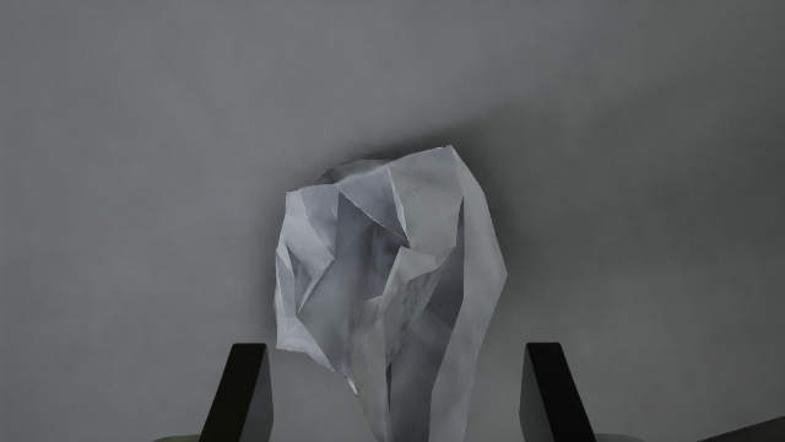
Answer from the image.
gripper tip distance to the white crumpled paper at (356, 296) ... 3.5 cm
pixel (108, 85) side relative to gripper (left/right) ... left
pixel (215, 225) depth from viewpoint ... 22.3 cm
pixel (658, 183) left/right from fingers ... right 7.9 cm
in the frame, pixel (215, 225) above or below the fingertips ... above
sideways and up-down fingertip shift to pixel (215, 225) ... left 5.7 cm and up 0.2 cm
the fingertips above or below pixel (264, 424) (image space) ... above
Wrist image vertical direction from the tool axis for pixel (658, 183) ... up
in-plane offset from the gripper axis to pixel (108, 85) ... left 8.3 cm and up 4.7 cm
